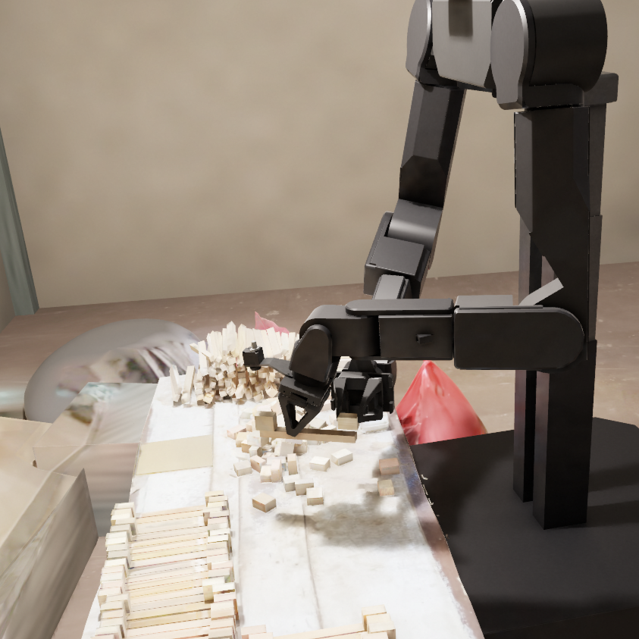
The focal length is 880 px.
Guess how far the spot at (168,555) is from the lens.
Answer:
About 4.2 feet.
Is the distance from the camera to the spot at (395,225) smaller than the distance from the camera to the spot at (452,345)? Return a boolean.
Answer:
false
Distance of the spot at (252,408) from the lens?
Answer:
Depth: 5.7 feet.
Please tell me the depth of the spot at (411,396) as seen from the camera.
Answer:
Looks like 6.8 feet.
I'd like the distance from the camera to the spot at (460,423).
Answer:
6.7 feet.
